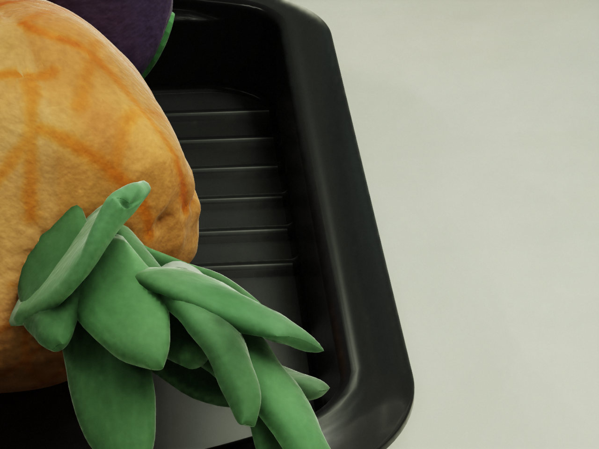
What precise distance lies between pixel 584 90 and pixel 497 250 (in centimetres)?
10.0

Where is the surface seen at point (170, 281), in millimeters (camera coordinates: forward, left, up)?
(329, 24, -10)

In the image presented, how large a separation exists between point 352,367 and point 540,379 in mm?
67

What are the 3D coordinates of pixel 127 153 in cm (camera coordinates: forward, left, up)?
(35.6, 3.4, 1.4)

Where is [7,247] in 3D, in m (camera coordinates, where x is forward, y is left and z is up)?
(0.350, 0.057, -0.004)

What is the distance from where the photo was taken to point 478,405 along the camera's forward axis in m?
0.407

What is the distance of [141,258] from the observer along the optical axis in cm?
34.2

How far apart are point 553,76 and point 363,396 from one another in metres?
0.223

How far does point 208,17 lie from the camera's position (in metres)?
0.533

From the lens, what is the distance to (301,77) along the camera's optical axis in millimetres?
483

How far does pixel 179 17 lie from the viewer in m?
0.533

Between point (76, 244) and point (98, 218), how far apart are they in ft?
0.062

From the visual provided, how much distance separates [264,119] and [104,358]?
206 mm

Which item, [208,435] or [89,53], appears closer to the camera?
[89,53]

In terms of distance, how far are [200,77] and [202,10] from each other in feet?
0.067

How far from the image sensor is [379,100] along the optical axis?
541 millimetres

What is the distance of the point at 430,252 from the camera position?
46.5 centimetres

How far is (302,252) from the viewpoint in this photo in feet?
1.473

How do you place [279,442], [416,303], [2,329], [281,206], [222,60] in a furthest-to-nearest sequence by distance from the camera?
[222,60] → [281,206] → [416,303] → [2,329] → [279,442]

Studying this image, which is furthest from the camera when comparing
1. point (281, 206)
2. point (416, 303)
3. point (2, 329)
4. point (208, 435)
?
point (281, 206)

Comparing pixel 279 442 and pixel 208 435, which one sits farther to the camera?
pixel 208 435

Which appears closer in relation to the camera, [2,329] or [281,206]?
[2,329]

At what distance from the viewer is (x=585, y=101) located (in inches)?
21.24
